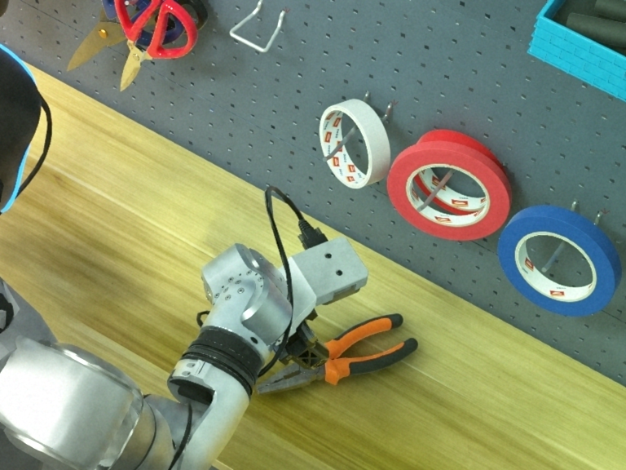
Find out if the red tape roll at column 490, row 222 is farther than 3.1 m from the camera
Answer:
no
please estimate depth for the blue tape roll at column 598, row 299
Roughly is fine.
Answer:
1.6 m
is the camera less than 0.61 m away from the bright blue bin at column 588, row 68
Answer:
no
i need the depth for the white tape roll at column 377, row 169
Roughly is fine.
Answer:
1.6 m
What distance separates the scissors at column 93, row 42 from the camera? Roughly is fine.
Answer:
1.7 m
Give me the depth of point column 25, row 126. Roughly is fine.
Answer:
1.1 m
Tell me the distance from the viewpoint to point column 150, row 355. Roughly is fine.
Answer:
1.7 m
